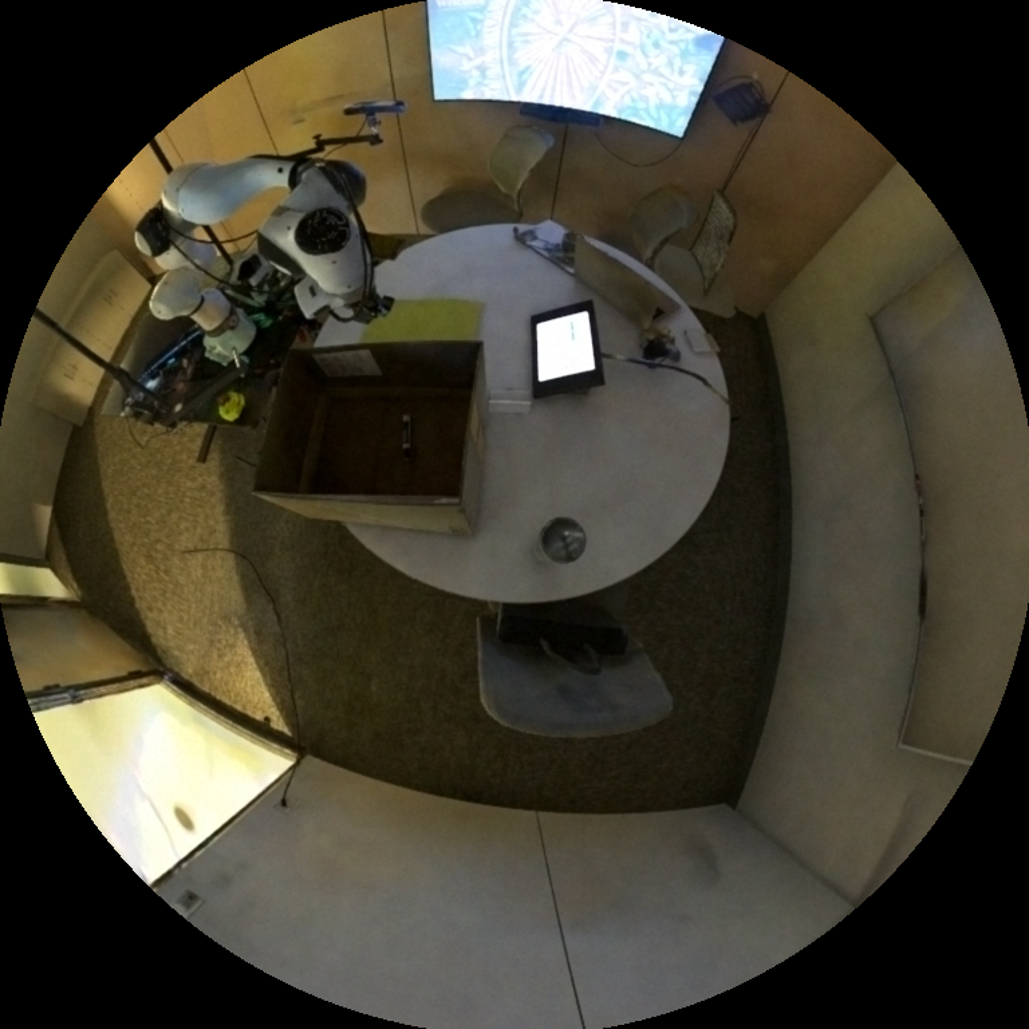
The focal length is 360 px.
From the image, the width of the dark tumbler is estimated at 0.092 metres.
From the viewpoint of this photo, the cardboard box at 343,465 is 0.868 metres away.
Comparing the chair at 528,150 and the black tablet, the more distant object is the chair.
